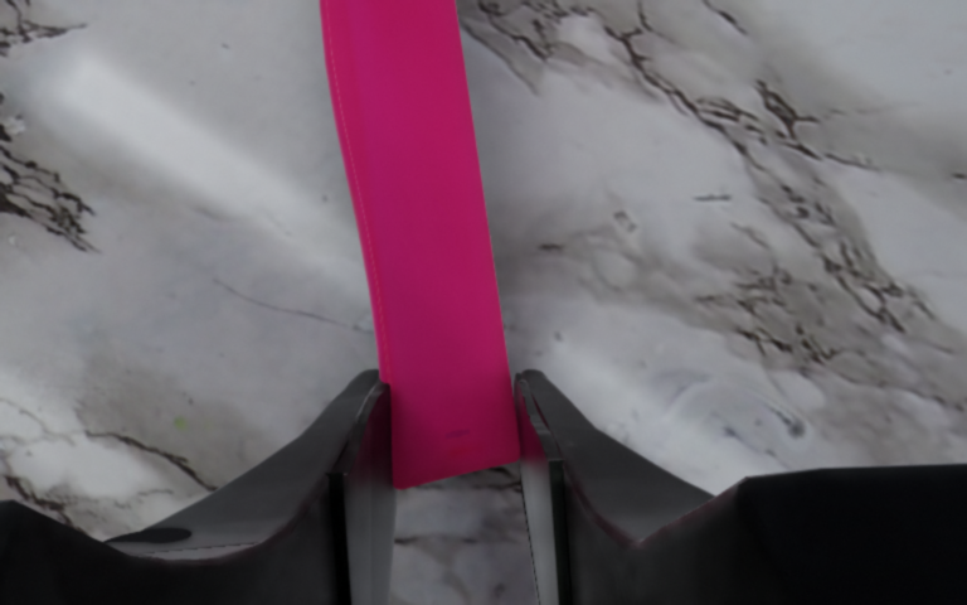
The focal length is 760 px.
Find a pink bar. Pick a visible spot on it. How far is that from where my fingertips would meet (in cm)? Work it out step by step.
Where the fingertips would meet: at (447, 373), depth ≈ 14.0 cm
Pink bar: at (365, 53), depth ≈ 14.4 cm
Forward = object depth − fingertip depth = 14.4 − 14.0 = 0.4 cm
Right of the fingertips ≈ -1.6 cm
Down from the fingertips ≈ -6.0 cm
Straight-line distance = √(forward² + right² + down²) = √(0.4² + (-1.6)² + (-6.0)²) = 6.2 cm
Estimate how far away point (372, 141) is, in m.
0.14
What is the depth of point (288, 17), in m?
0.20
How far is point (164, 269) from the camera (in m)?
0.19
